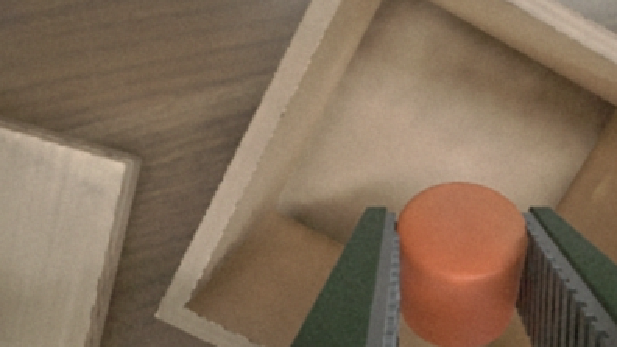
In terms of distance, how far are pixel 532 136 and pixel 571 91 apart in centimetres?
2.3

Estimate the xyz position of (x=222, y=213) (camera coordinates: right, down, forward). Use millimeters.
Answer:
(-20, 9, 138)

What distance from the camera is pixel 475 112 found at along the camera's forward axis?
0.205 meters

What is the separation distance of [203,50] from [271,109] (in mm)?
103

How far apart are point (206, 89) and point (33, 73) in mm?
68

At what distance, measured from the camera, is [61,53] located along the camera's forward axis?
0.234 meters

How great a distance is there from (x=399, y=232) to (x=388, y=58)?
11.3 cm

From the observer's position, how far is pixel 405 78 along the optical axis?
0.208m

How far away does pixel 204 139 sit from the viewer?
0.231 metres

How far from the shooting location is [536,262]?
3.85 inches

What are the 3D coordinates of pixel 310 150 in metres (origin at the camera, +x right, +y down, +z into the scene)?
(0.002, -0.010, 0.221)

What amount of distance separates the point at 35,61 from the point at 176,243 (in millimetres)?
90

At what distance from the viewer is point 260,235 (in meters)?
0.202

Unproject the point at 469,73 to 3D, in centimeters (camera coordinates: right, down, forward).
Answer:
(6.2, -3.9, 20.2)

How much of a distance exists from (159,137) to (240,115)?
3.4 centimetres

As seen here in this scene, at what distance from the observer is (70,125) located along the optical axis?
0.240 metres

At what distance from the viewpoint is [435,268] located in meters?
0.102

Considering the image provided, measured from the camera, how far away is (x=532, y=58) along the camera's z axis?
196 mm
